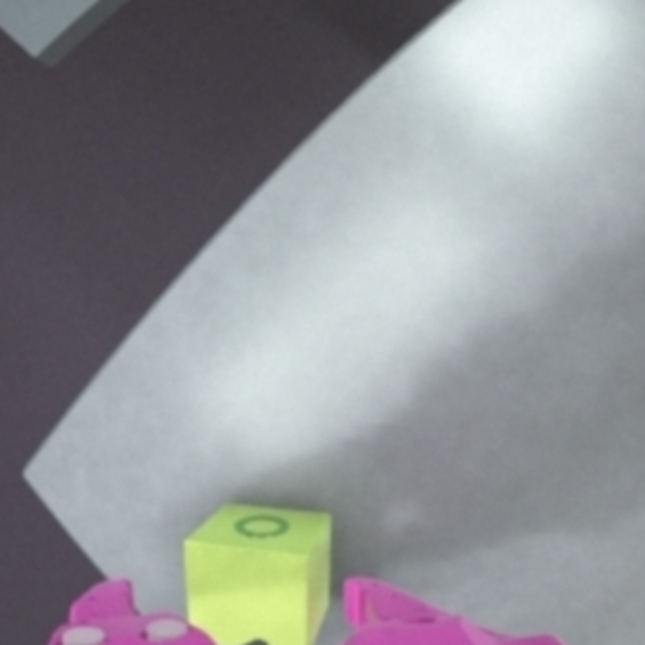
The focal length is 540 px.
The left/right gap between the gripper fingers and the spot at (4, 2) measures 217 millimeters to the left.
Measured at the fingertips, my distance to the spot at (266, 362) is 61 millimeters.
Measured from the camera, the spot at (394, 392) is 139 millimeters away.
